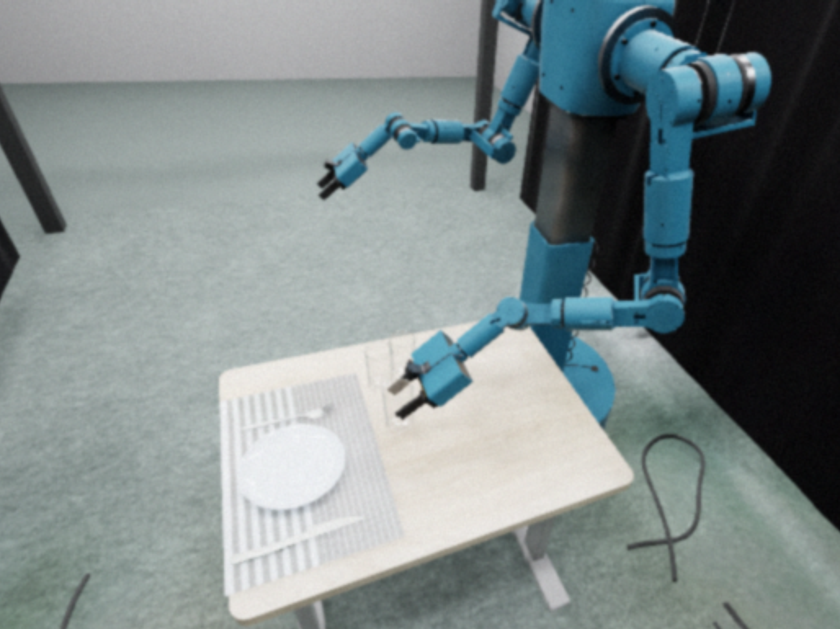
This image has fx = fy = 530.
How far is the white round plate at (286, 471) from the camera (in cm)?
101.9
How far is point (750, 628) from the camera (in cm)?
149.5
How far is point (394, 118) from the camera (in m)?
1.514
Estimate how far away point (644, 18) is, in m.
0.988
